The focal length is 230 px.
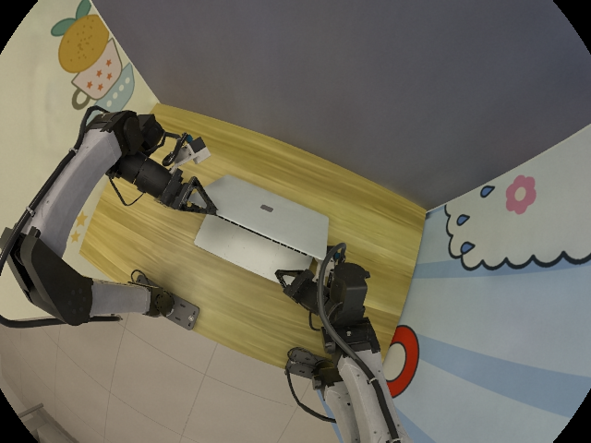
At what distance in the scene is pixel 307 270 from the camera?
1.474 ft

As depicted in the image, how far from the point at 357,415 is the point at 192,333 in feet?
4.006

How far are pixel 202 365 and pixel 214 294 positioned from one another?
37.20 inches

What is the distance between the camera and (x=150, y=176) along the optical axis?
0.338 m

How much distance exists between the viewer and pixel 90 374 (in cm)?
96.5

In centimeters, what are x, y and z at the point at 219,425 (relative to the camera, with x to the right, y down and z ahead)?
(-48.8, 130.5, 104.1)

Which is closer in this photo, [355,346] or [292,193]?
[355,346]

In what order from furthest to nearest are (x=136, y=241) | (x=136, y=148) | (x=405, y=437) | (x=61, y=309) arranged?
1. (x=136, y=241)
2. (x=136, y=148)
3. (x=405, y=437)
4. (x=61, y=309)

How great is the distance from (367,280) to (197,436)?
62.26 inches

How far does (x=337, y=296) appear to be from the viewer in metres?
0.378

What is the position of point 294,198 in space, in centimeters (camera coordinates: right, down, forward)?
(-0.4, -6.1, 63.4)

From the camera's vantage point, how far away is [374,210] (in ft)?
2.146

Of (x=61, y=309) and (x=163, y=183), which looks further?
(x=163, y=183)

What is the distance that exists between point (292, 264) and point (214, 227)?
0.731ft

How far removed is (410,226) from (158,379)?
162.2 centimetres

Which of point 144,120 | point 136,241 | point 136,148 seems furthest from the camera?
point 136,241

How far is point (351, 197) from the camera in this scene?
2.147 feet

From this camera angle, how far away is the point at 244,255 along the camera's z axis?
57.9cm

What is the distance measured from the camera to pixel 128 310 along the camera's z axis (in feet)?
1.060

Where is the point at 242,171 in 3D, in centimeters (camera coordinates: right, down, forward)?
(-14.9, -14.1, 63.5)

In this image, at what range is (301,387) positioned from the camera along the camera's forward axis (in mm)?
1168

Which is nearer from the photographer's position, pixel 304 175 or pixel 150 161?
pixel 150 161

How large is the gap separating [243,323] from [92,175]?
1.565ft
